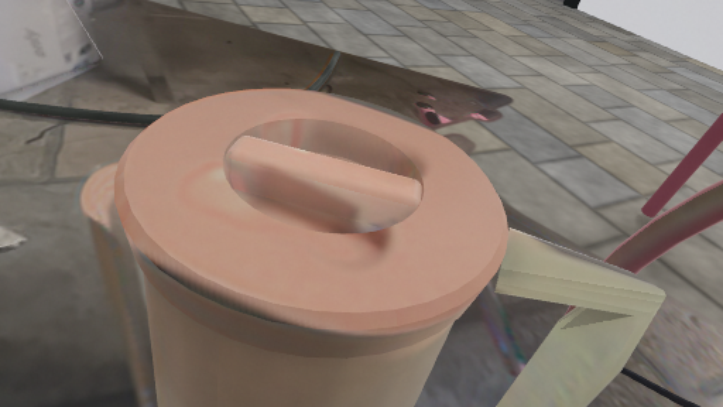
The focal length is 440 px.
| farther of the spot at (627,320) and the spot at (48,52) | the spot at (48,52) |
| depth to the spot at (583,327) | 16 cm |
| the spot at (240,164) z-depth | 15 cm |
